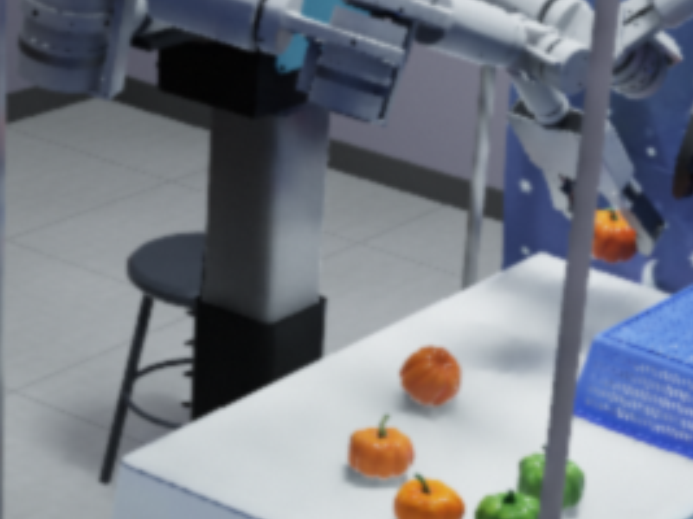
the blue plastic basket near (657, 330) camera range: 3.08 m
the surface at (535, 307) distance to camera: 3.41 m
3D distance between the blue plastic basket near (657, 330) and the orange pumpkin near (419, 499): 0.54 m
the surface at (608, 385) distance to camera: 3.04 m
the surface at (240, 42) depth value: 2.69 m
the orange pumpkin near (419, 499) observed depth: 2.70 m
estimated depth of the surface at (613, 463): 2.94 m
